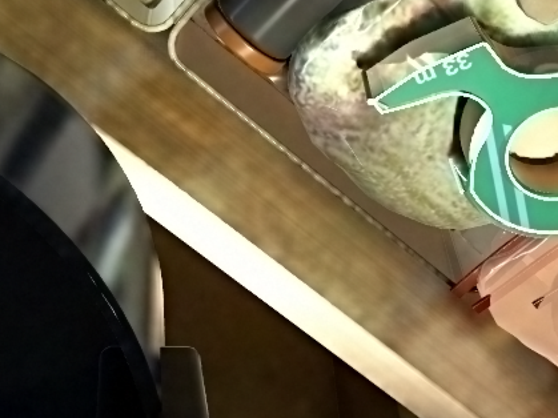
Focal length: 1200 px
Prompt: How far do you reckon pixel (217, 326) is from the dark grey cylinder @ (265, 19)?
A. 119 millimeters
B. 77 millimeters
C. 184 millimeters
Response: A.

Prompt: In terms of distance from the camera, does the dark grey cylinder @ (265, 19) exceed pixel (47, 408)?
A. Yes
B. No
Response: A.

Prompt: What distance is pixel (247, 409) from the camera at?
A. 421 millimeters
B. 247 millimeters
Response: A.

